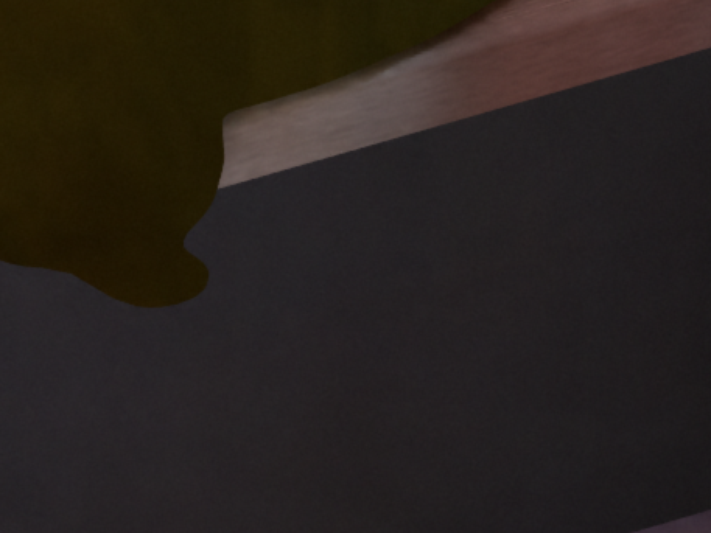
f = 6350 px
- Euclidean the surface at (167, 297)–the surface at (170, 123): 0.12 meters
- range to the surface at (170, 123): 2.51 meters
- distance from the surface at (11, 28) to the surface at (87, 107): 0.07 meters
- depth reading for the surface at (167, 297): 2.41 meters
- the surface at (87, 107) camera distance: 2.52 meters
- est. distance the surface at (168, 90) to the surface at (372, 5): 0.10 meters
